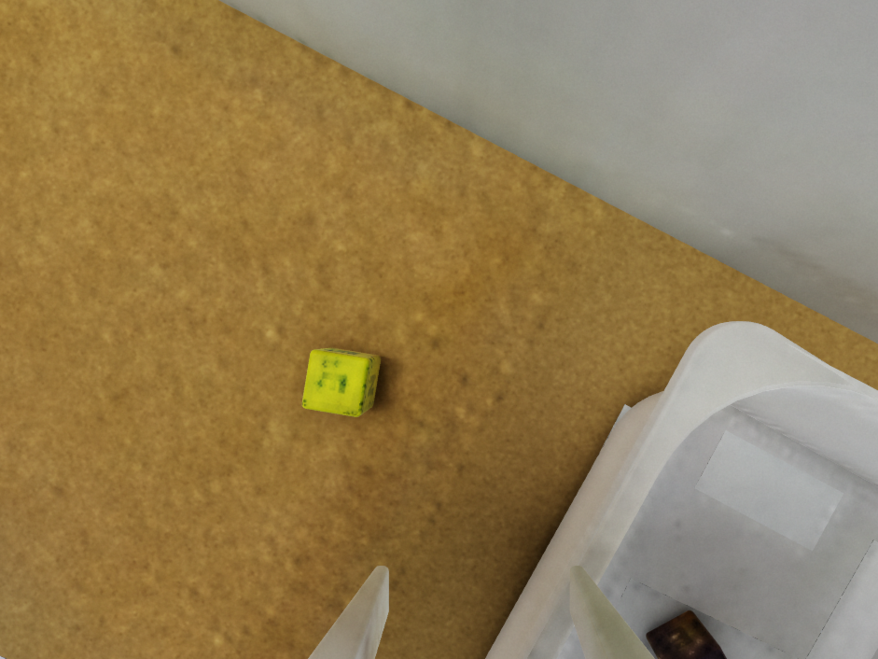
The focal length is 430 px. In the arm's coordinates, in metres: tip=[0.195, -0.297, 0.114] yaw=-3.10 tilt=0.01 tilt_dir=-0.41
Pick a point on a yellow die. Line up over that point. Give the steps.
Yellow die: at (355, 375)
Where the gripper would land: (477, 470)
Offset right in the image ≈ -0.073 m
Offset up in the image ≈ 0.069 m
Image right, in the arm's axes = (cos(yaw), sin(yaw)) = (cos(-3.10), sin(-3.10)) = (-0.999, -0.042)
Image up, in the arm's axes = (-sin(yaw), cos(yaw)) = (0.042, -0.999)
Move = offset right × image right + offset up × image up = -0.073 × (-0.999, -0.042) + 0.069 × (0.042, -0.999) = (0.076, -0.066) m
New position = tip + move = (0.195, -0.297) + (0.076, -0.066) = (0.271, -0.363) m
Distance to move = √(0.076² + (-0.066)²) = 0.101 m
Lined up to begin with (within 0.02 m)? 0.101 ≥ 0.02, so no
